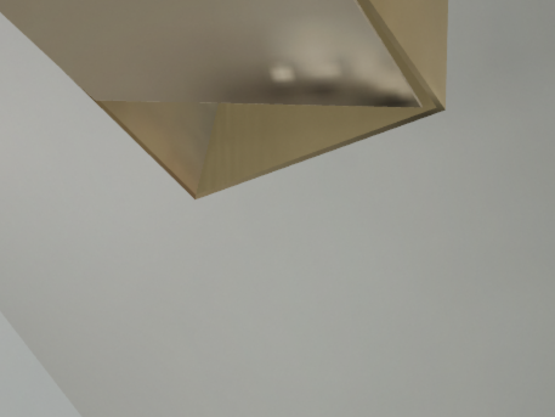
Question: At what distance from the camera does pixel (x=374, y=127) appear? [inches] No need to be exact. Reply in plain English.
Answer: Around 29 inches.

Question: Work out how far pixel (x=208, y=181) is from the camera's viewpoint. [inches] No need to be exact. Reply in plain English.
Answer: About 33 inches.

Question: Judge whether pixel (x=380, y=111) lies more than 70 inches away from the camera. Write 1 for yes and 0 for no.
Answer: 0

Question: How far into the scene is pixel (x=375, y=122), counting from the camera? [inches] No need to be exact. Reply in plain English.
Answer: Looks like 29 inches.

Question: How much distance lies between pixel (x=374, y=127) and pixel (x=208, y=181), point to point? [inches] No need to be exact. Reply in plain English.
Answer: 7 inches

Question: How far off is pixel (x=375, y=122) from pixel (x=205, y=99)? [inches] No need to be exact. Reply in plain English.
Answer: Estimated: 5 inches.

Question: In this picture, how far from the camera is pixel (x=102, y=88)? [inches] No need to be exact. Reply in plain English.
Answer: Somewhere near 29 inches.

